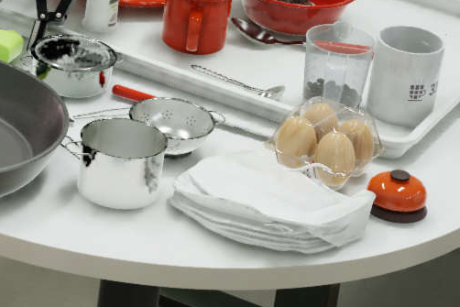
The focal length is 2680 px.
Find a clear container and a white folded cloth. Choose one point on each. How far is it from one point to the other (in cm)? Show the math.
Clear container: at (345, 71), depth ≈ 309.9 cm
White folded cloth: at (264, 213), depth ≈ 285.0 cm
Gap across the image ≈ 18.7 cm
Depth gap = 309.9 - 285.0 = 24.9 cm
Straight-line distance = √(gap across the image² + depth gap²) = √(18.7² + 24.9²) = 31.1 cm
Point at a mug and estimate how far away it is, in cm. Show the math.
Position in the image: (393, 71)
Opposite edges: (397, 125), (413, 25)
Apparent size = √((413 - 397)² + (125 - 25)²) = 101 px
Actual size ≈ 12.4 cm
Distance = focal length × actual size / apparent size = 2680 × 12.4 / 101 = 329.0 cm
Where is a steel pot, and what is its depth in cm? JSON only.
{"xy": [121, 147], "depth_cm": 297.3}
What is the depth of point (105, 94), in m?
3.155
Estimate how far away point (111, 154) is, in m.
2.976
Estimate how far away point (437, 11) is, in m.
3.462
